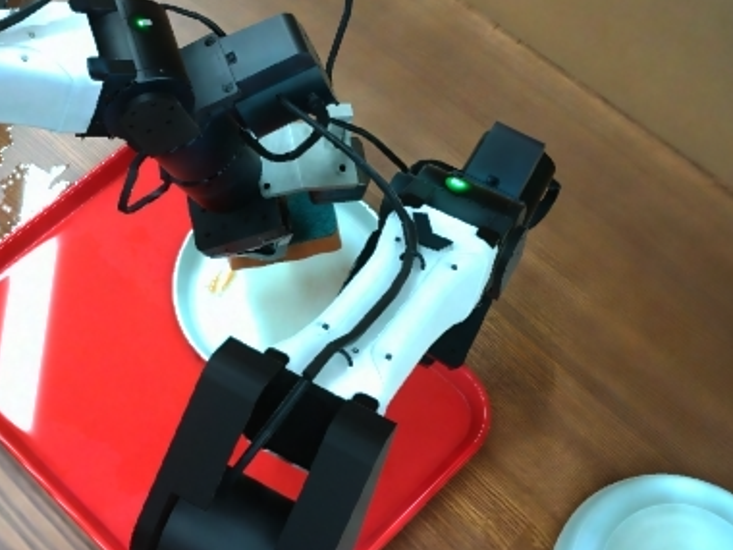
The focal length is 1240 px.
distance camera to pixel <226, 128>: 808 mm
nearer of pixel <120, 267> and pixel <141, 128>: pixel <141, 128>
closer: pixel <390, 477> or pixel <126, 126>: pixel <126, 126>
pixel <668, 192> camera distance: 1097 mm
estimated depth of pixel <68, 294>: 1028 mm
